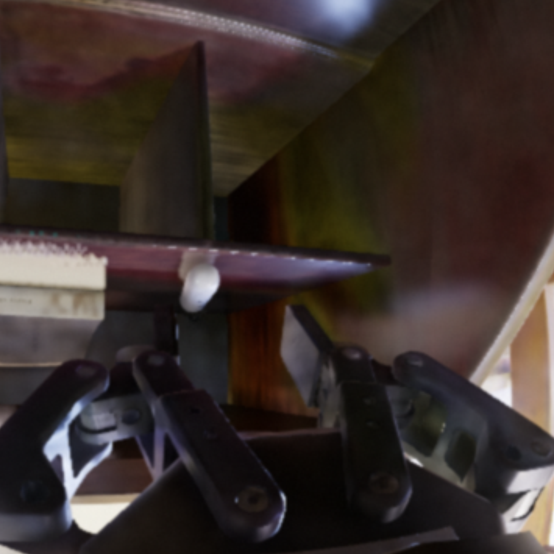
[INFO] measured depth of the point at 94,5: 20.5 centimeters
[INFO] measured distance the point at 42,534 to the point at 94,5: 24.3 centimeters
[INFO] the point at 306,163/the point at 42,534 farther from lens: the point at 306,163
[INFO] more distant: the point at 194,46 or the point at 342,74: the point at 342,74
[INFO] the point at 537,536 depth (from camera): 59.1 centimeters
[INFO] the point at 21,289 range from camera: 28.6 centimeters
